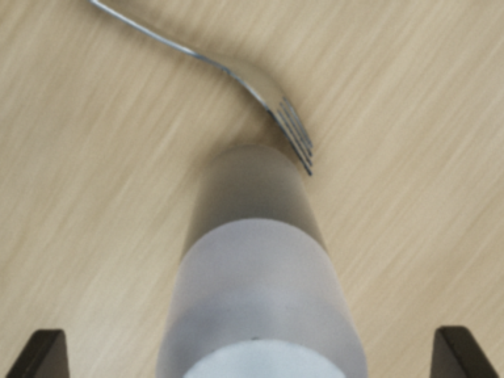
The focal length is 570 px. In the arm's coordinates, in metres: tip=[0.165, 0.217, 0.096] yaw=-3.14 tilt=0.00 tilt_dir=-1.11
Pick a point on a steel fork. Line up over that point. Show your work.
Steel fork: at (261, 85)
Spot straight below the gripper: (249, 199)
Error right in the picture ≈ 0.005 m
Error up in the picture ≈ 0.053 m
Picture right, in the arm's axes = (cos(yaw), sin(yaw)) = (cos(-3.14), sin(-3.14)) = (-1.000, -0.002)
Picture up, in the arm's axes = (-sin(yaw), cos(yaw)) = (0.002, -1.000)
Move = error right × picture right + error up × picture up = 0.005 × (-1.000, -0.002) + 0.053 × (0.002, -1.000) = (-0.005, -0.053) m
Target = tip + move = (0.165, 0.217) + (-0.005, -0.053) = (0.160, 0.164) m
Length of the move = √((-0.005)² + (-0.053)²) = 0.053 m
Lined up before moving (within 0.02 m)? 0.053 ≥ 0.02, so no
